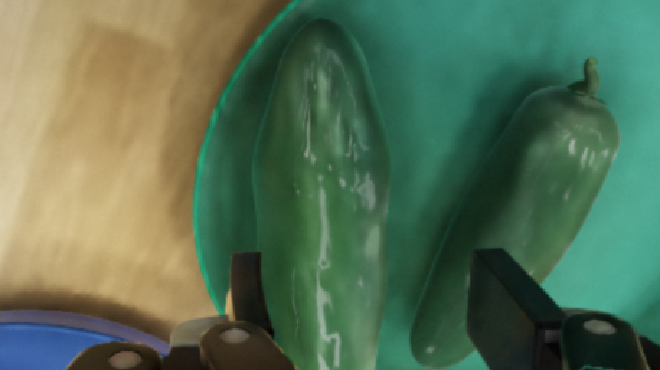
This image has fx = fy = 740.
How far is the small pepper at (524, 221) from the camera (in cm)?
21.1
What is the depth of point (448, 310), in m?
0.232
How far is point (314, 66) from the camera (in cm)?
19.0
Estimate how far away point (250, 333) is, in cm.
12.3
